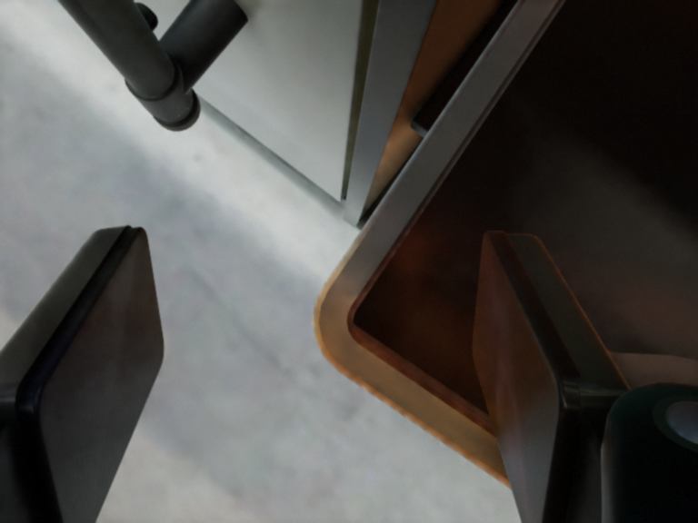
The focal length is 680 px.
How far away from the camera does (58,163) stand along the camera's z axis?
432 mm

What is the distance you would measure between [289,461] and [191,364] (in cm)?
8.7

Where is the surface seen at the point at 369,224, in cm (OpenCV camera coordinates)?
(0.3, -0.5, 9.8)

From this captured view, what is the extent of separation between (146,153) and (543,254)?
1.279ft

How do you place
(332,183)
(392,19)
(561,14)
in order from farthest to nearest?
(332,183) > (561,14) > (392,19)

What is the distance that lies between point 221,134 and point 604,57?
0.269 meters

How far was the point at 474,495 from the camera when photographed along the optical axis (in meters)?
0.425

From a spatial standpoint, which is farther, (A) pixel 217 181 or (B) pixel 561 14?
(A) pixel 217 181

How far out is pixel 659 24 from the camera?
22.9 centimetres

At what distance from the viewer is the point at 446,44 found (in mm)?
167

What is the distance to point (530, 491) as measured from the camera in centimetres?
6.9

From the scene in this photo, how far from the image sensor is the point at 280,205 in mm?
434

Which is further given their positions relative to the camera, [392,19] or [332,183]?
[332,183]

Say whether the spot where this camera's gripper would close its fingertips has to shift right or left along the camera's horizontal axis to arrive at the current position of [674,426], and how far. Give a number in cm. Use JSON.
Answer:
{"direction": "right", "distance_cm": 2.8}

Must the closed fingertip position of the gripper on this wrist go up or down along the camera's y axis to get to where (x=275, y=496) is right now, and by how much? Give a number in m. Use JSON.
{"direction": "down", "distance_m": 0.142}

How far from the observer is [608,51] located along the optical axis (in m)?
0.228

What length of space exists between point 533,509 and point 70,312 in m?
0.051

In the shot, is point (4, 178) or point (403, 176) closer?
point (403, 176)

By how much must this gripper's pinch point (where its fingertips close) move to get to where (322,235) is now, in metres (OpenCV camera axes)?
(-0.013, -0.022, 0.336)

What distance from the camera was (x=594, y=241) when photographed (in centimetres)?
22.3

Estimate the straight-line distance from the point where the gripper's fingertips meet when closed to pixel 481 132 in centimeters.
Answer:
14.3

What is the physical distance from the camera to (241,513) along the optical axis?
420mm

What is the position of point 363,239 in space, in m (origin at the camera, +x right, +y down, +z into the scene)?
(0.002, -0.003, 0.097)

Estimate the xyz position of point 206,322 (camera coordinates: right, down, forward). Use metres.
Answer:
(-0.090, 0.039, 0.428)

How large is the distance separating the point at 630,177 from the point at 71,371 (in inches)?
8.02

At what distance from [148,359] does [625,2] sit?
0.209 metres

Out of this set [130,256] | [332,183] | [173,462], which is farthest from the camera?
[173,462]
